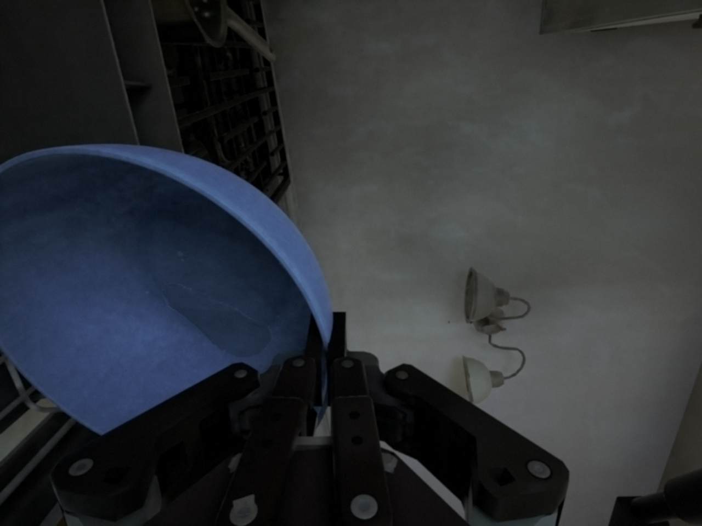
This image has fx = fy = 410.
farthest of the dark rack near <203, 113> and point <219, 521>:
the dark rack near <203, 113>
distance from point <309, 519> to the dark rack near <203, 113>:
66cm
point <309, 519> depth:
9cm
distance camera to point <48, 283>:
22cm
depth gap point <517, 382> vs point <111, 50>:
149cm
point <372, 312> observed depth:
158cm
